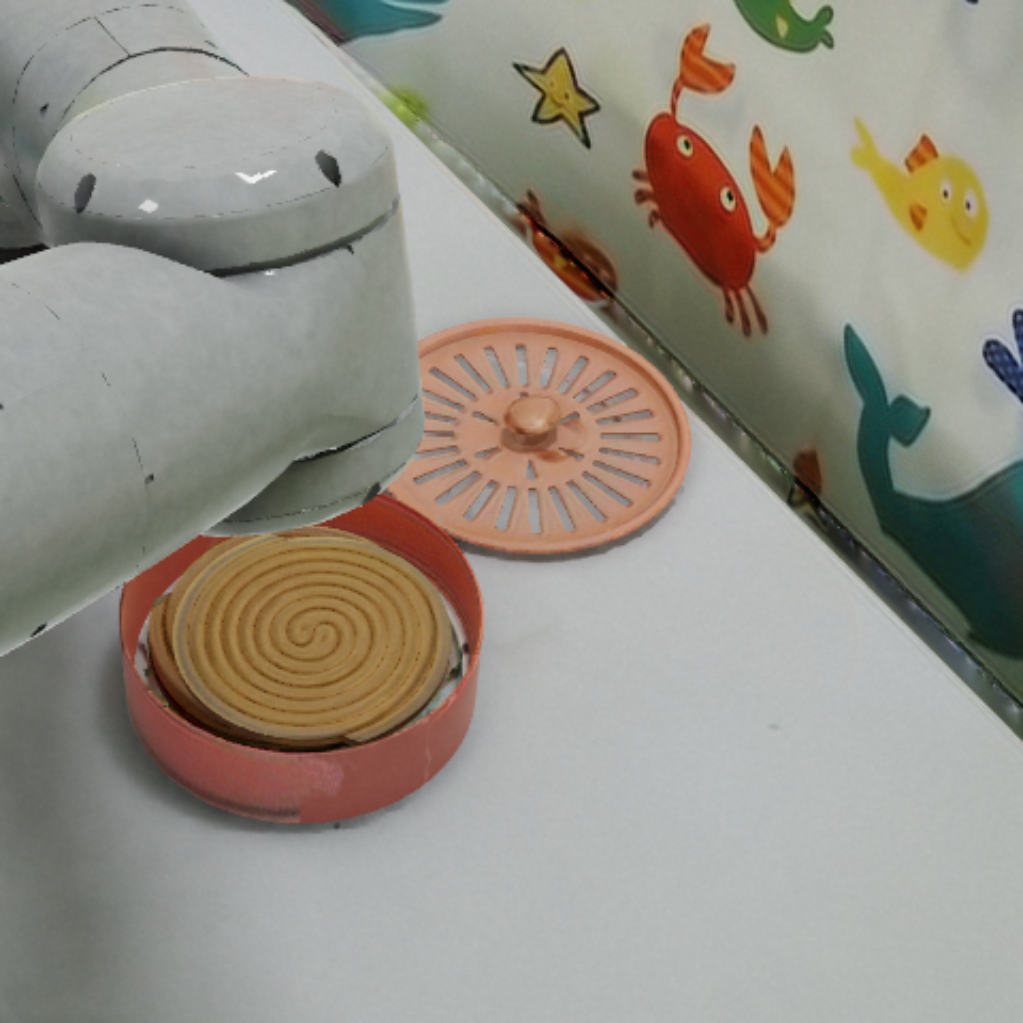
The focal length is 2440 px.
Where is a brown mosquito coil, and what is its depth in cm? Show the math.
Location: (307, 648)
Edges: (172, 633), (451, 649)
Size in pixels = √((451 - 172)² + (649 - 633)²) = 279 px
Physical size ≈ 12.0 cm
Distance from the camera = focal length · physical size / size in pixels = 2440 · 12.0 / 279 = 104.9 cm
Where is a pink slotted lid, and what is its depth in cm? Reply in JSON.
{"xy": [521, 420], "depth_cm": 119.0}
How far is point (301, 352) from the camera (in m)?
0.652
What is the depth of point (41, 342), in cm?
60.0
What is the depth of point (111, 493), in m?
0.604
